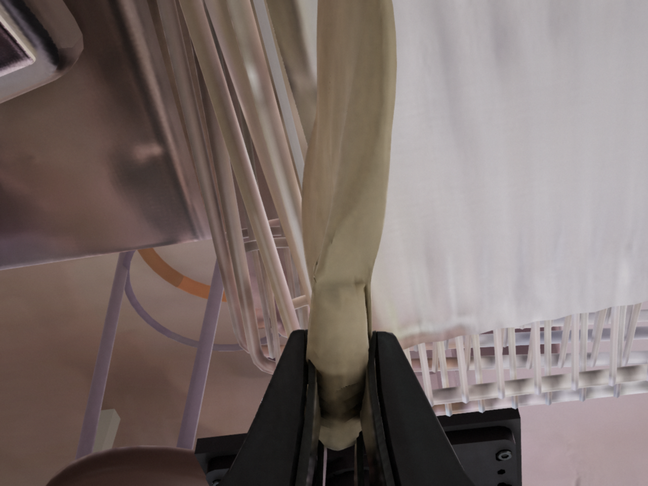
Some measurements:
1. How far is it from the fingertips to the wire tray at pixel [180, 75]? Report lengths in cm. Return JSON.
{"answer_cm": 15.7}
